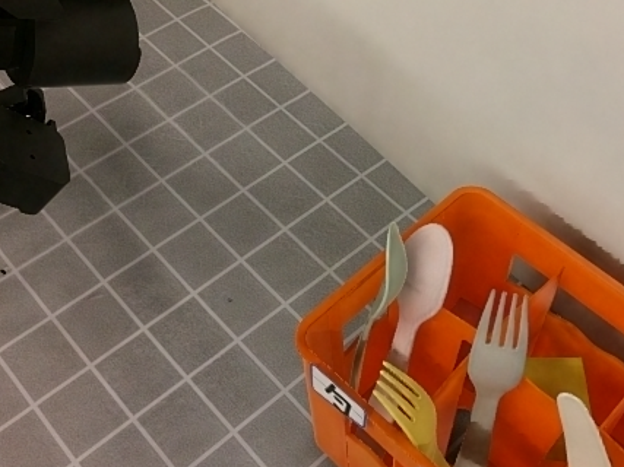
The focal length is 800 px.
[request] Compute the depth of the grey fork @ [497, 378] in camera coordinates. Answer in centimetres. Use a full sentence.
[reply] From where the picture was taken, the grey fork @ [497, 378] is about 35.8 cm away.
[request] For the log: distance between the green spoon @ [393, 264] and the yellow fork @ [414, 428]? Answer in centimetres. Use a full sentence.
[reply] The green spoon @ [393, 264] and the yellow fork @ [414, 428] sit about 7.2 cm from each other.
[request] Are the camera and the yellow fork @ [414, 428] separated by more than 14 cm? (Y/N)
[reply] Y
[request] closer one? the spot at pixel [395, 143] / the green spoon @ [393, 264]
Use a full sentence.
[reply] Between the spot at pixel [395, 143] and the green spoon @ [393, 264], the one closer to the camera is the green spoon @ [393, 264].
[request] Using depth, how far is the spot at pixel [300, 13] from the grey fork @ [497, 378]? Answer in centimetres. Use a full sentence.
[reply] The segment joining the spot at pixel [300, 13] and the grey fork @ [497, 378] has a length of 33.8 cm.
